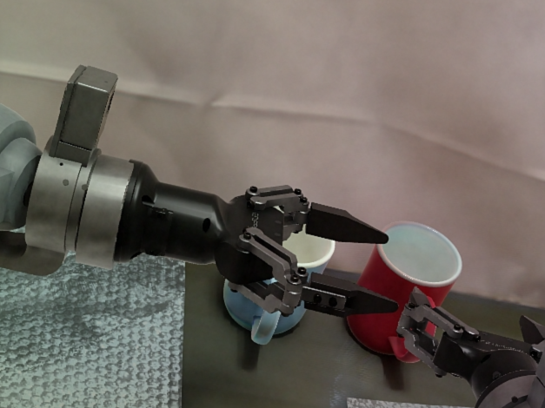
Operator: Which has the lower depth value, the point at <323, 332> or the point at <30, 167>?
Robot: point at <30, 167>
Operator: Which has the lower depth value, the point at <332, 236> or the point at <540, 372>?
Robot: point at <540, 372>
Operator: Tell me how far into the scene the point at <434, 340> sits, measured from the camera. Measure in cm. Digits only.
Robot: 82
Operator: Looking at this photo, what's the depth of the point at <212, 223>, in cm? Digits only.
Robot: 73
Operator: Between the point at <30, 167> and the point at <332, 236>, what's the distance, in cm? Digits only.
Robot: 22
Operator: Based on this photo, what's the distance between the point at <435, 340> and the point at <323, 332>, in cm? Digits only.
Robot: 21
